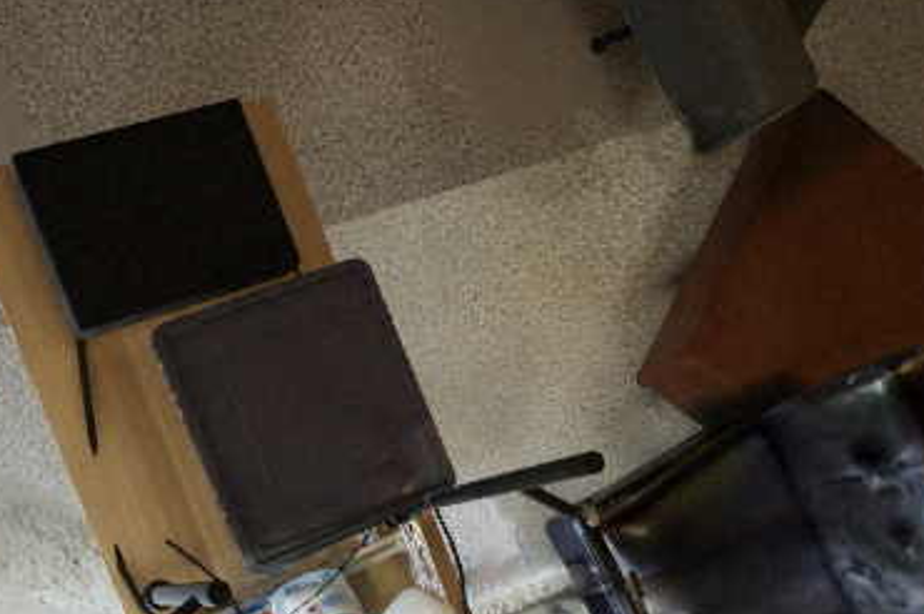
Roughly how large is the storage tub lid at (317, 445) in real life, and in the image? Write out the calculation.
True size ≈ 44.8 cm
Edges: (255, 292), (354, 533)
Apparent size = √((354 - 255)² + (533 - 292)²) = 261 px
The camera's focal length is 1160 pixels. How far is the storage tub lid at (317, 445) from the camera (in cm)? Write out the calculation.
Depth = focal length · true size / apparent size = 1160 · 44.8 / 261 = 199.1 cm
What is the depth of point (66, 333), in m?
2.036
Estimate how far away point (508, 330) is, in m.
3.144
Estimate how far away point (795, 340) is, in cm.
304.4
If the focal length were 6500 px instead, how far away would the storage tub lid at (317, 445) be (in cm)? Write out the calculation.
Depth = focal length · true size / apparent size = 6500 · 44.8 / 261 = 1115.7 cm
